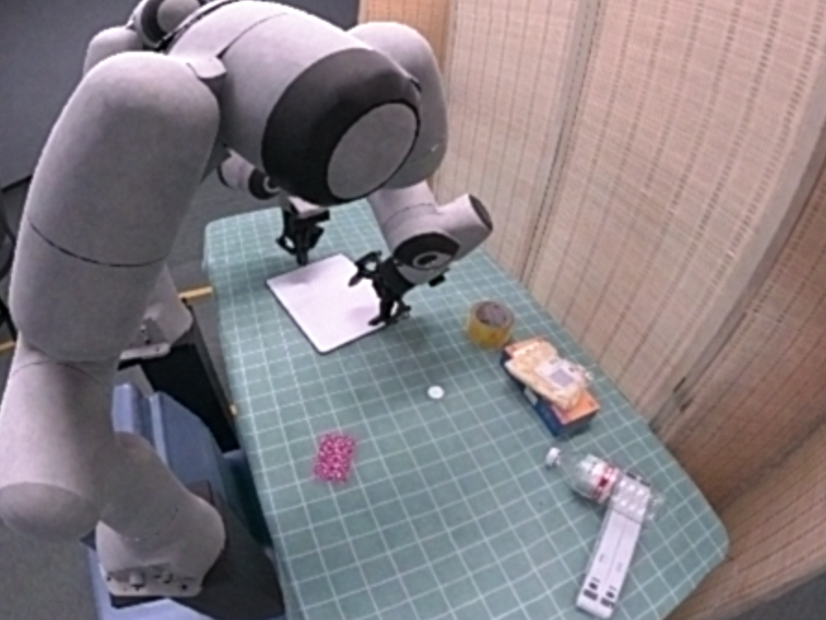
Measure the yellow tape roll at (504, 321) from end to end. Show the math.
Real size ≈ 9.2 cm
Edges: (468, 317), (510, 331)
Size in the image = √((510 − 468)² + (331 − 317)²) = 44 px
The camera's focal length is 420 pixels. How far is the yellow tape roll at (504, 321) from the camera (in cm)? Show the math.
Depth = focal length × real size ÷ size in the image = 420 × 9.2 ÷ 44 = 87.8 cm
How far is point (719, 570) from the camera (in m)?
0.698
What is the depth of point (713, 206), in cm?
50.2
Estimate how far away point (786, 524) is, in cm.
54.4
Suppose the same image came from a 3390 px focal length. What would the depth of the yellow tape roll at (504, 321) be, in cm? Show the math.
Depth = focal length × real size ÷ size in the image = 3390 × 9.2 ÷ 44 = 708.8 cm
